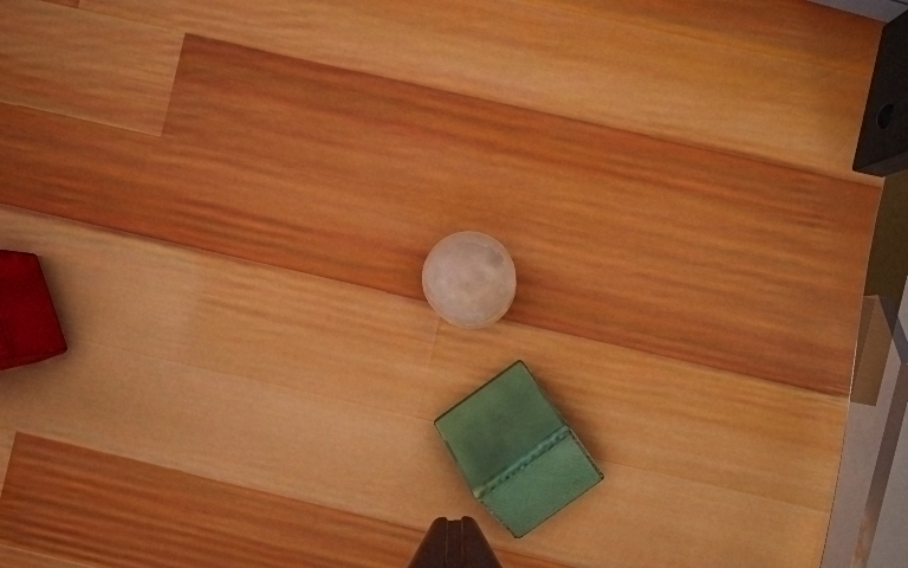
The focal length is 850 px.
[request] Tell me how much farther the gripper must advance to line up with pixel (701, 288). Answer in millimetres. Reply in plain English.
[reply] The gripper's remaining advance to be level with pixel (701, 288) is 107 mm.
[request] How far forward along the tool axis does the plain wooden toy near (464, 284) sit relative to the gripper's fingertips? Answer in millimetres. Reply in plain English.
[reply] Counting only the direction the gripper points, the plain wooden toy near (464, 284) is ahead of the jaw tips by 65 mm.
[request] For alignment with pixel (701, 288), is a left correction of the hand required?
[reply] no
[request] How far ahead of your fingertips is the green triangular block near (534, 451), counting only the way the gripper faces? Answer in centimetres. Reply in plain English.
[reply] Along the tool axis, the green triangular block near (534, 451) sits beyond the tool tip by 6.5 cm.
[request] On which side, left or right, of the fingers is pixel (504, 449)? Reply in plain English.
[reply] To reach pixel (504, 449), the hand has to go right.
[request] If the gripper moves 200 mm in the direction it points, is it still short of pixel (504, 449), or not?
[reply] no
